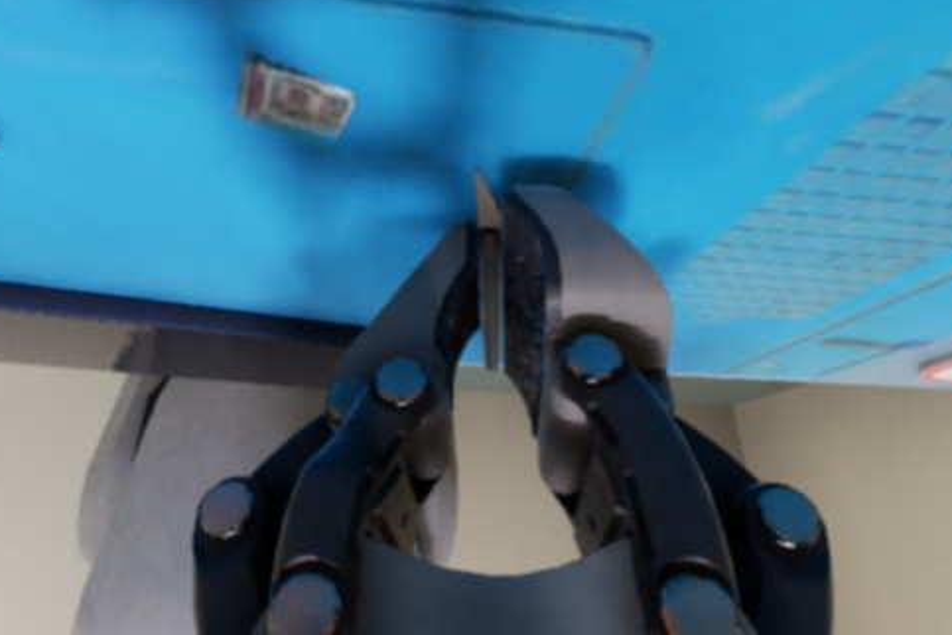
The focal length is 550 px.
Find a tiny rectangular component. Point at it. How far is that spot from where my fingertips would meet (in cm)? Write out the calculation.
Where the fingertips would meet: at (489, 226), depth ≈ 13.2 cm
Tiny rectangular component: at (286, 87), depth ≈ 8.9 cm
Forward = object depth - fingertip depth = 8.9 - 13.2 = -4.3 cm
Right of the fingertips ≈ -3.6 cm
Down from the fingertips ≈ -1.8 cm
Distance = sqrt(forward^2 + right^2 + down^2) = sqrt((-4.3)^2 + (-3.6)^2 + (-1.8)^2) = 5.9 cm
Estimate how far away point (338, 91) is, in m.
0.09
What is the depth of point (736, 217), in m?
0.13
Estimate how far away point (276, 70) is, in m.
0.09
